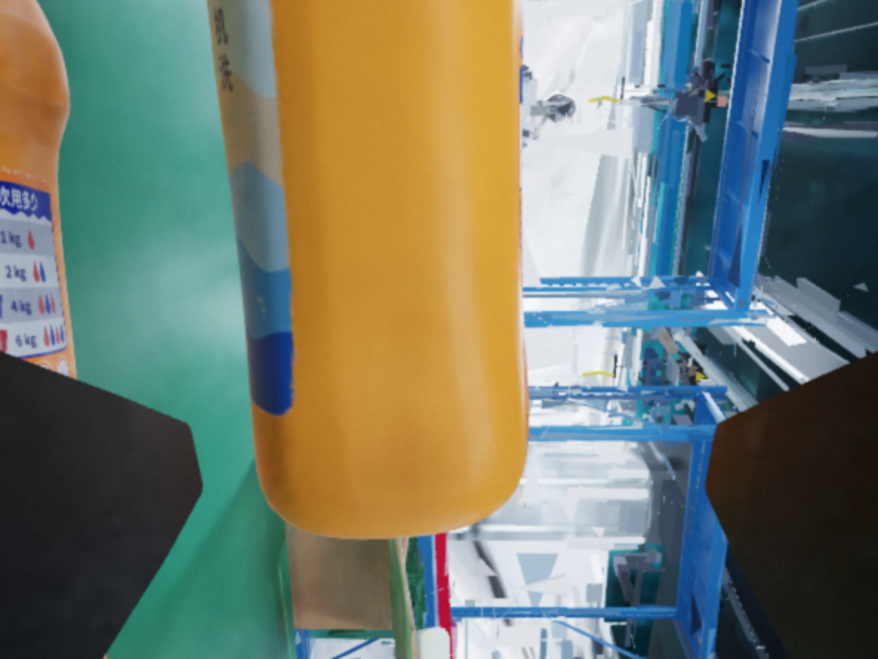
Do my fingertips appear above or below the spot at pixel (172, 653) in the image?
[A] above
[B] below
[A]
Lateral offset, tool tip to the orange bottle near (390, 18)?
Left by 12 millimetres
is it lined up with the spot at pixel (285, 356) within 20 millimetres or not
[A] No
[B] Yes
[A]
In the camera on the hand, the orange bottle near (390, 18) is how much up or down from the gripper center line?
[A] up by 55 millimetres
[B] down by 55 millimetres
[A]
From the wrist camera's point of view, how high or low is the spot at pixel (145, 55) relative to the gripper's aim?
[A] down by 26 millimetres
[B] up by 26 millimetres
[B]
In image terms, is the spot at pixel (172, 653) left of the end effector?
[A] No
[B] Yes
[B]
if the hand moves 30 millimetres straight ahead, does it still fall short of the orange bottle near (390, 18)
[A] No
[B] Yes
[B]
